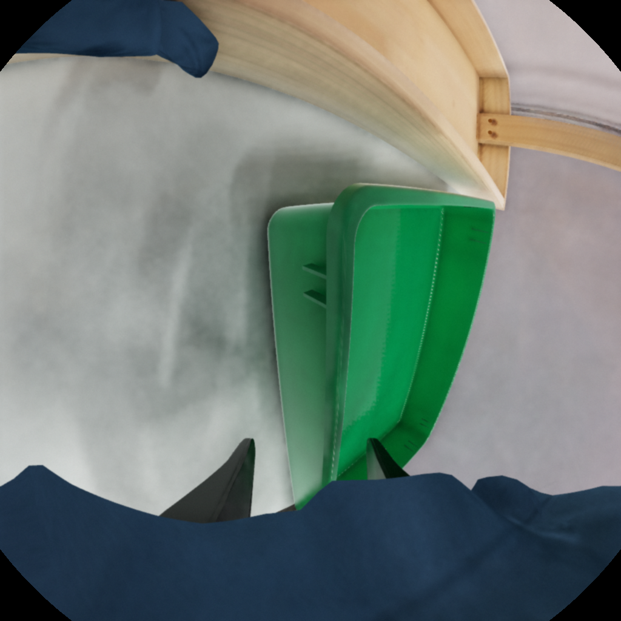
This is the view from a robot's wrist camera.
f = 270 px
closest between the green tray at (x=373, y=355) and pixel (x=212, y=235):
Pixel (x=212, y=235)
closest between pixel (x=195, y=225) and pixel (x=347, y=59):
Pixel (x=347, y=59)
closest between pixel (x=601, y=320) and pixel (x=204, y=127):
Pixel (x=204, y=127)
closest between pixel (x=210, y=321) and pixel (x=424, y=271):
Pixel (x=210, y=321)
